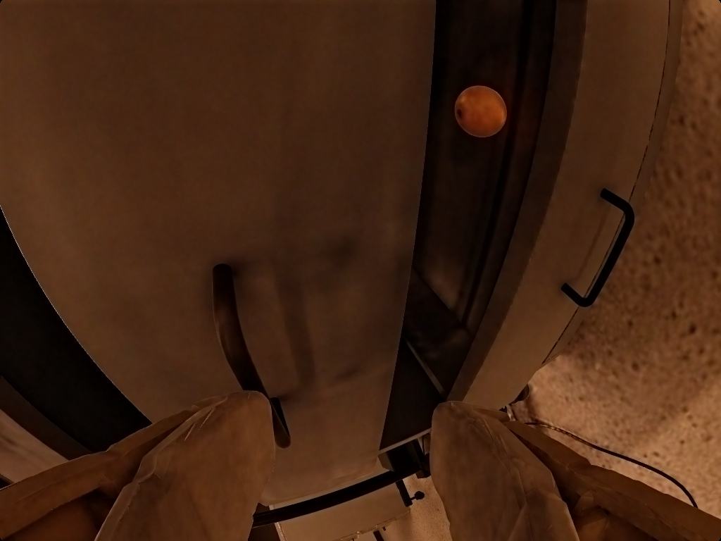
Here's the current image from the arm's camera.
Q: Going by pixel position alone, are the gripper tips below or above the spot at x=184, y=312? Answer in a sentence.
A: In the image, the gripper tips are below the spot at x=184, y=312.
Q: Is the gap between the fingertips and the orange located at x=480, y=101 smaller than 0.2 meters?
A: No
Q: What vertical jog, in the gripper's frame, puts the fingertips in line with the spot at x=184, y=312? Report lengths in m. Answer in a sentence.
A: Move 0.030 meters up.
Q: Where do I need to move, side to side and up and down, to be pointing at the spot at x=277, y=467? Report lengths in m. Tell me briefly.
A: 0.065 meters left and 0.117 meters down, then it's aligned.
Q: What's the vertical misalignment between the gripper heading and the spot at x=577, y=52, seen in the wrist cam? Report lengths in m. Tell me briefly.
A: Roughly 0.149 meters up.
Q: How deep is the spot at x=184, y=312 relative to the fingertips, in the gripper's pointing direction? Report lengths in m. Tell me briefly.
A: 0.019 meters forward.
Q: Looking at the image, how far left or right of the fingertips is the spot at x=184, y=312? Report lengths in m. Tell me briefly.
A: Looks like 0.060 meters left.
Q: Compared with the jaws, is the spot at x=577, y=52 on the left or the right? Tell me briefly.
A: Right, that's it.
